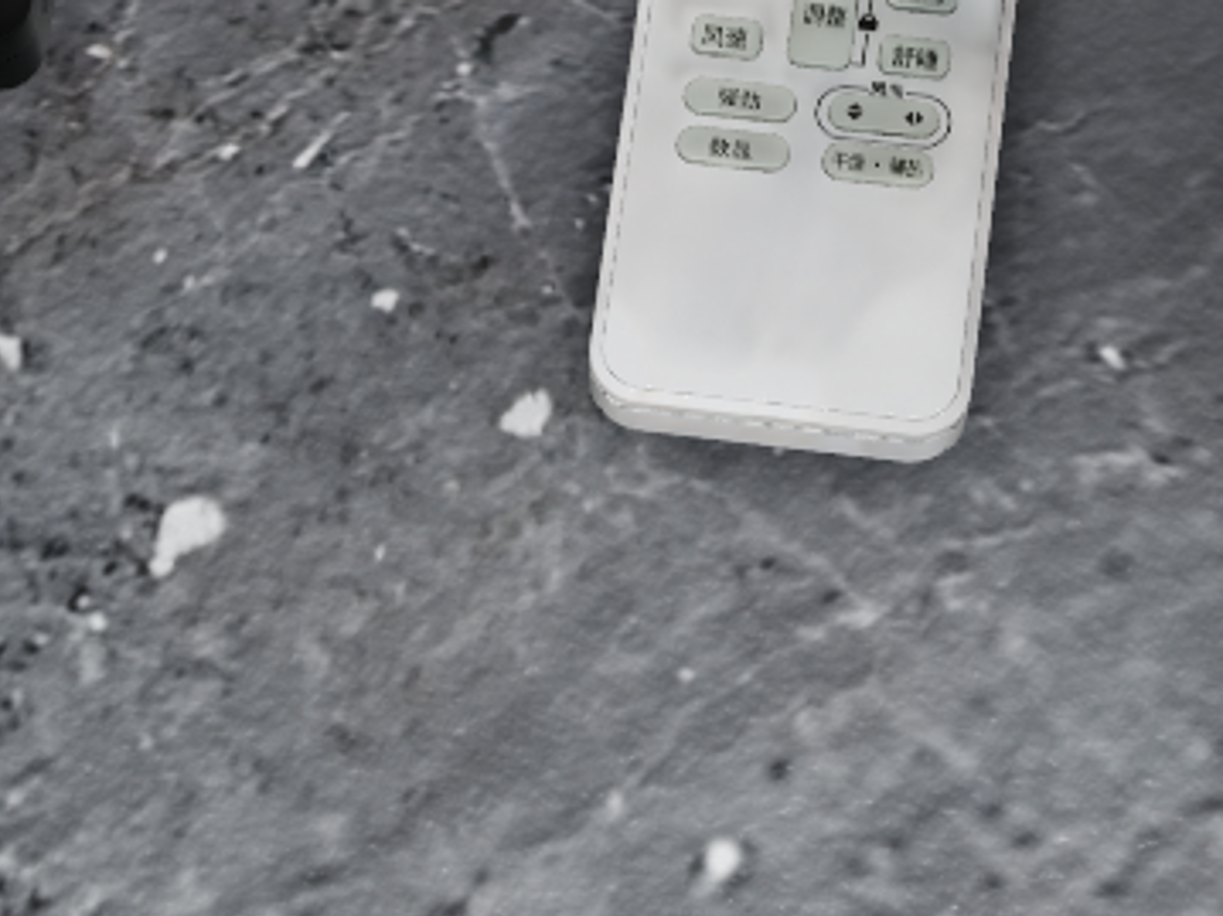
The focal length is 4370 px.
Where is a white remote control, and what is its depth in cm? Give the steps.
Location: (720, 274)
Edge pixels: (613, 180), (991, 224)
Size in pixels = √((991 - 613)² + (224 - 180)²) = 381 px
Physical size ≈ 5.4 cm
Depth = focal length × physical size / size in pixels = 4370 × 5.4 / 381 = 61.9 cm
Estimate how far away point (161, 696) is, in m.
0.621
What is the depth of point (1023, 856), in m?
0.608
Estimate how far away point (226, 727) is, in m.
0.619
